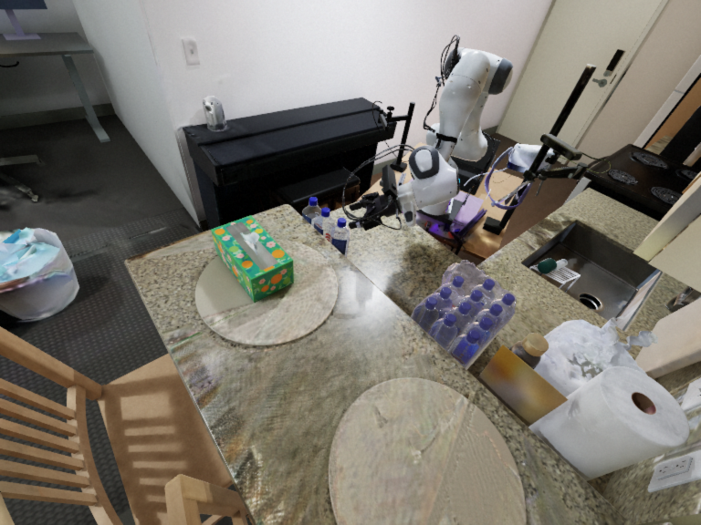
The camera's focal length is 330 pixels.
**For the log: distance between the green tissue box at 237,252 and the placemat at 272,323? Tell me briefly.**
204 millimeters or so.

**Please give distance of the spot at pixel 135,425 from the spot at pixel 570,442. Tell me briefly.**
Just about 1105 millimeters.

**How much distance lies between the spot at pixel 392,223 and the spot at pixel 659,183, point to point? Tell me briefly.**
Straight line: 1621 millimeters.

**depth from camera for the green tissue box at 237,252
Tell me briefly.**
Looks like 845 millimeters.

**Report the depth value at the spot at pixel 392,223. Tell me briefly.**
The camera is 1362 millimeters from the spot at pixel 392,223.

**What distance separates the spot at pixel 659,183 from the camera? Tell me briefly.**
The depth is 1801 millimeters.

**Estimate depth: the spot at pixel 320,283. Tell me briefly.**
The spot at pixel 320,283 sits about 922 millimeters away.

